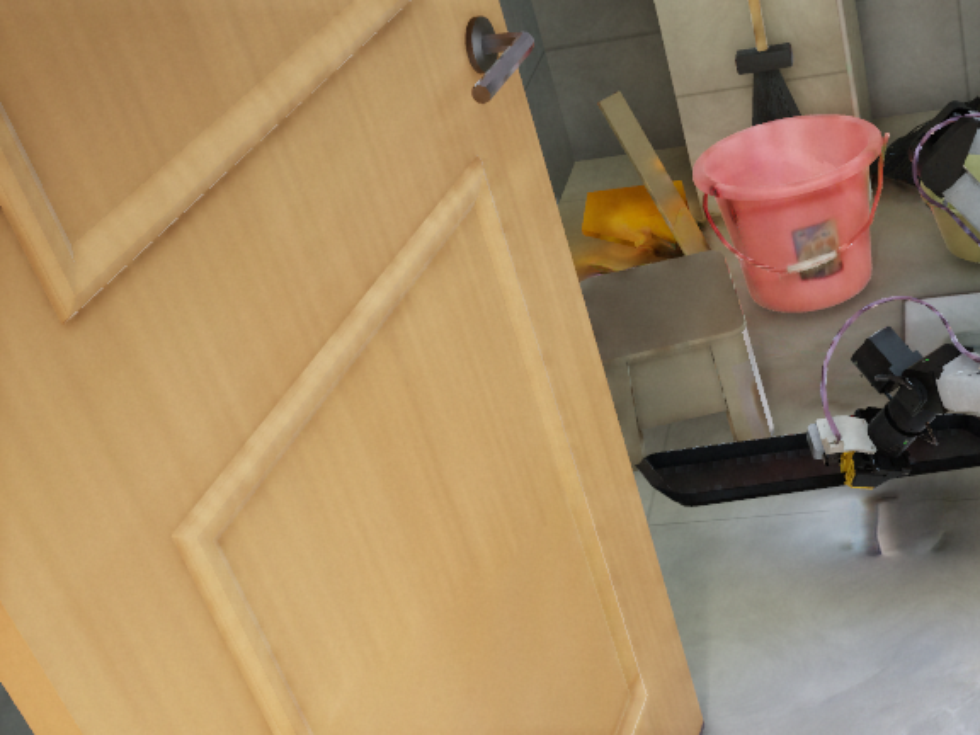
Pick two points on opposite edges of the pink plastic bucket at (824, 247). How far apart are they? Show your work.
Real span: about 38.5 cm
Edge pixels: (770, 309), (795, 117)
Span in the image = sqrt((795 - 770)^2 + (309 - 117)^2) = 194 px
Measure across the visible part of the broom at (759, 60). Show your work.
Real span: about 11.1 cm
Edge pixels: (736, 66), (792, 54)
Span in the image = sqrt((792 - 736)^2 + (66 - 54)^2) = 57 px
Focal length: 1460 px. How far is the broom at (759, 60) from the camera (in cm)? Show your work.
Depth = focal length * real span / span in the image = 1460 * 11.1 / 57 = 284.3 cm
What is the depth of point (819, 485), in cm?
196.4
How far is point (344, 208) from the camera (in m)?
1.12
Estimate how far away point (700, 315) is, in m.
2.38
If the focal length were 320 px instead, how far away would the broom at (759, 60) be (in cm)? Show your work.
Depth = focal length * real span / span in the image = 320 * 11.1 / 57 = 62.3 cm
